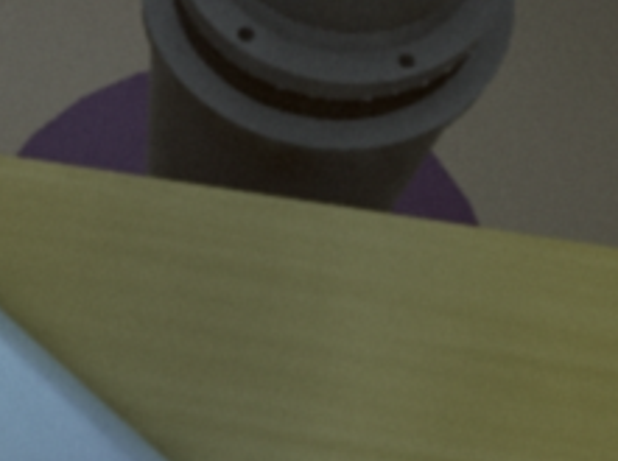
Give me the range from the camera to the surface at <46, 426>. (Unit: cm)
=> I'd say 18.6 centimetres.
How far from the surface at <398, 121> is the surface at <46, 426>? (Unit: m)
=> Roughly 0.185 metres in a straight line.
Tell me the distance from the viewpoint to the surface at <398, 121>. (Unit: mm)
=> It's about 293 millimetres away.
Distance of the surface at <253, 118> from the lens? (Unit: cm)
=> 28.0 centimetres, roughly.
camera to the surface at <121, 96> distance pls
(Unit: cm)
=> Around 75.2 centimetres.
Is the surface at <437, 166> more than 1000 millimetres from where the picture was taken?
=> No.
